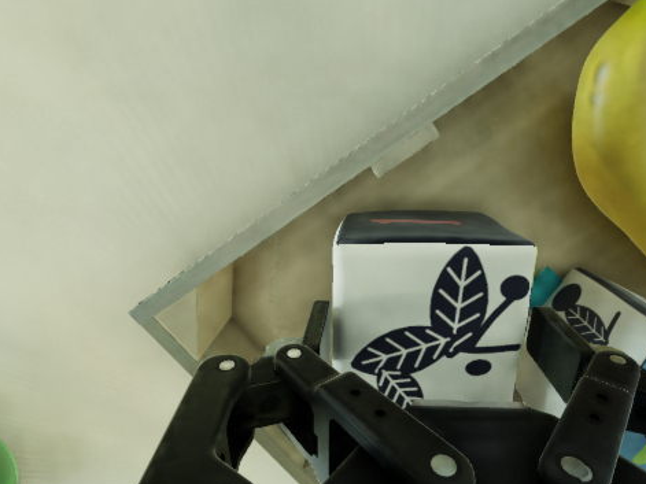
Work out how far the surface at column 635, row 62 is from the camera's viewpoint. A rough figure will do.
13 cm
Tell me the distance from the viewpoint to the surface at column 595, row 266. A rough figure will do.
20 cm
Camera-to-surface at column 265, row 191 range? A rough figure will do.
22 cm
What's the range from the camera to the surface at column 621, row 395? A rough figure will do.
8 cm
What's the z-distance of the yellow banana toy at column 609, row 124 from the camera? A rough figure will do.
14 cm
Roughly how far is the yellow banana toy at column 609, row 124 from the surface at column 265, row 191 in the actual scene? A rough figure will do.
17 cm
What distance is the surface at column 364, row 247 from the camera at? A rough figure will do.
13 cm
